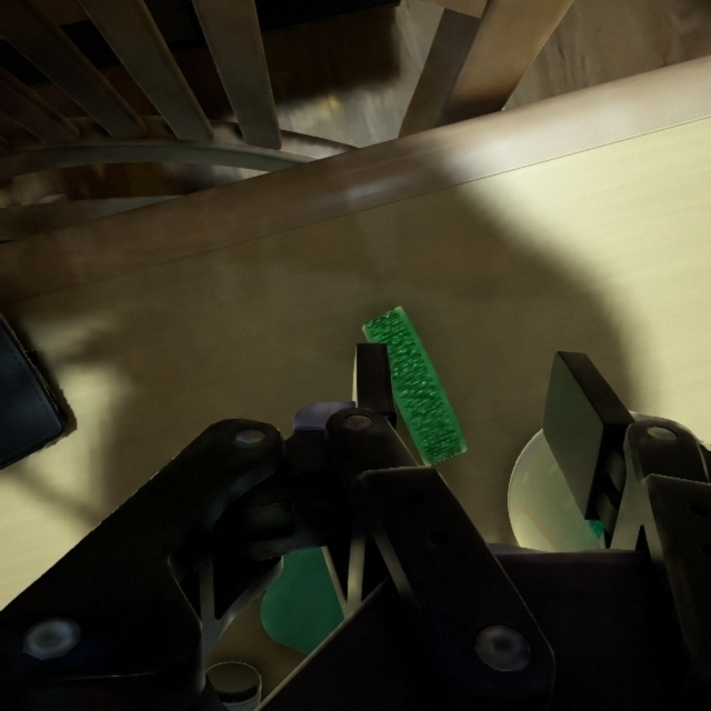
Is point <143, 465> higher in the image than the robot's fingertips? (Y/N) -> N
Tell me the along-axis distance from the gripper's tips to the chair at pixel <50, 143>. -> around 35.2 centimeters
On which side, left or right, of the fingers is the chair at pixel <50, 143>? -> left
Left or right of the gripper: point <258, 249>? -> left
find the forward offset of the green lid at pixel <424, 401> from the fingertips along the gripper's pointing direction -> around 6.9 centimeters
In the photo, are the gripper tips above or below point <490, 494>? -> above
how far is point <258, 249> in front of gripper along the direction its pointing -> around 13.8 centimeters
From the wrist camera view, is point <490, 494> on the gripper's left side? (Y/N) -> N
